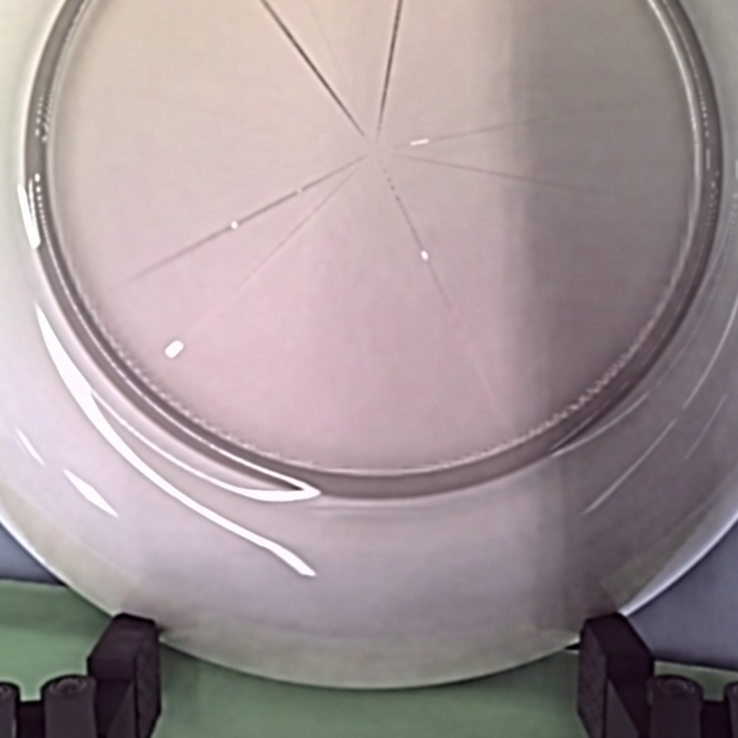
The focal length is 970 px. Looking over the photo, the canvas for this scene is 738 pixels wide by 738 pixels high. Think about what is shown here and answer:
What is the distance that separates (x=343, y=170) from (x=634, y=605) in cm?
8.8

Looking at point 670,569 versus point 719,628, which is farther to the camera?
point 719,628

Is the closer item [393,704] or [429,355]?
[429,355]

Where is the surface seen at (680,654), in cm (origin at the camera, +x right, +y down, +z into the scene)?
(6.0, 5.5, 18.8)

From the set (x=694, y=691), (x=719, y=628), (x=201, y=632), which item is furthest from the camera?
(x=719, y=628)

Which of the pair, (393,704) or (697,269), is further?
(393,704)

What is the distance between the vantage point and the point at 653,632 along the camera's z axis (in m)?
0.188

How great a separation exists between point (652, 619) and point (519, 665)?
0.028 m

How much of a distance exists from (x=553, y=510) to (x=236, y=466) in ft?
0.162

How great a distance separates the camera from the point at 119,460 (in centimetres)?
15.0

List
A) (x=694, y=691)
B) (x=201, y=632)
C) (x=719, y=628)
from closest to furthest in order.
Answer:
(x=694, y=691) → (x=201, y=632) → (x=719, y=628)

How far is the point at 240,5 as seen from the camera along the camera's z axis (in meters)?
0.157

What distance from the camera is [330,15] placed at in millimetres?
158

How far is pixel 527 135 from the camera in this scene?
15.6cm

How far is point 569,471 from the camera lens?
5.93 inches

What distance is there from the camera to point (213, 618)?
15.5cm

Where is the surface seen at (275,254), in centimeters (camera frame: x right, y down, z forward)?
(-1.5, -1.8, 15.3)

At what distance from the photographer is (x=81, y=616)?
0.587 ft

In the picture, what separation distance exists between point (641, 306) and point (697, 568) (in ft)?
0.208

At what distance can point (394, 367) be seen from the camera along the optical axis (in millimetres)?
151

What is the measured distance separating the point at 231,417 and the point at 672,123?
8.5 cm

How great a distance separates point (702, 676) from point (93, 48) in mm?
156

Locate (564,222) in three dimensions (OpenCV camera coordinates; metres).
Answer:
(0.031, -0.023, 0.155)
